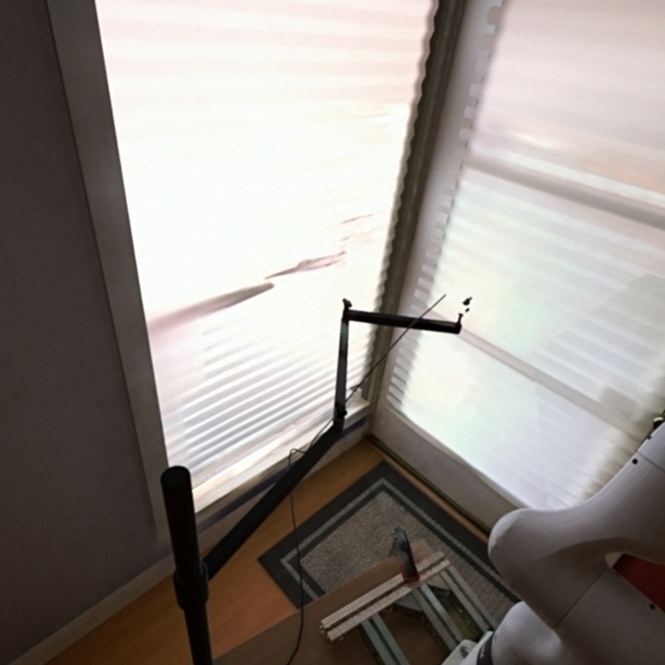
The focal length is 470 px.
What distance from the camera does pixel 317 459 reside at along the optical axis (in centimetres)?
78.5

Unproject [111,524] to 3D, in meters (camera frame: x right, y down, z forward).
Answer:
(-0.641, 0.557, 1.335)

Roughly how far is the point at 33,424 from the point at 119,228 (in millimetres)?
478

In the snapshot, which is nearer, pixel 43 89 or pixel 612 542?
pixel 612 542

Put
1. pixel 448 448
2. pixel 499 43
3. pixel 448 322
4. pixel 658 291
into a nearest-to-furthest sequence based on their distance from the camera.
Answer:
pixel 448 322 → pixel 658 291 → pixel 499 43 → pixel 448 448

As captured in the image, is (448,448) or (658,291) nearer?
(658,291)

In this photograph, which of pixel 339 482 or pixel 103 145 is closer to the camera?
pixel 103 145

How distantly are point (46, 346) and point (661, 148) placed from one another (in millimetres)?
1429

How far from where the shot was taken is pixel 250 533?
664 mm

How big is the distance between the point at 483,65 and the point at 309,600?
5.872 feet

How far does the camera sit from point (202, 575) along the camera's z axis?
0.579 metres

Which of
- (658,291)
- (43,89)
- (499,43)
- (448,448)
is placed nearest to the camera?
(43,89)

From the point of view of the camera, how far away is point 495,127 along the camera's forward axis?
135.3cm

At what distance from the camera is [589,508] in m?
0.582

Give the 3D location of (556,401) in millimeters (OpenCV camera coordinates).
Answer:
(710, 219, 1475)

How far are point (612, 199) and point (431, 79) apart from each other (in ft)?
2.074

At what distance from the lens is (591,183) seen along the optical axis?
1.220 m

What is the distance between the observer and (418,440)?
79.91 inches

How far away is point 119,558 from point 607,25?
1942 mm

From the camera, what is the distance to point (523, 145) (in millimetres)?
1310

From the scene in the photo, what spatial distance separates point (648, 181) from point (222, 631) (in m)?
1.796

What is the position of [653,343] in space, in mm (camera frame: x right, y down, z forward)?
(838, 31, 1220)

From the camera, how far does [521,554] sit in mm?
599
